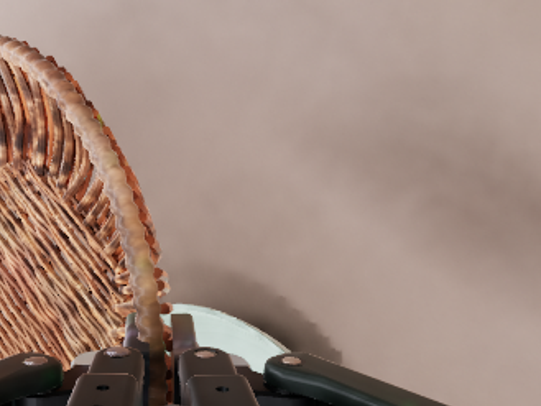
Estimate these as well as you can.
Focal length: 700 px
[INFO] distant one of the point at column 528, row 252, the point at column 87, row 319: The point at column 528, row 252.
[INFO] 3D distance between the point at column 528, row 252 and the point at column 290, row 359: 172 mm.
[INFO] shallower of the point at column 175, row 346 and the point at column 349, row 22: The point at column 175, row 346.
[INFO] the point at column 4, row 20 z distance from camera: 472 mm.
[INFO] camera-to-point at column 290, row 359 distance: 157 mm.
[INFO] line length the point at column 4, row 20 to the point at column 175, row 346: 378 mm.
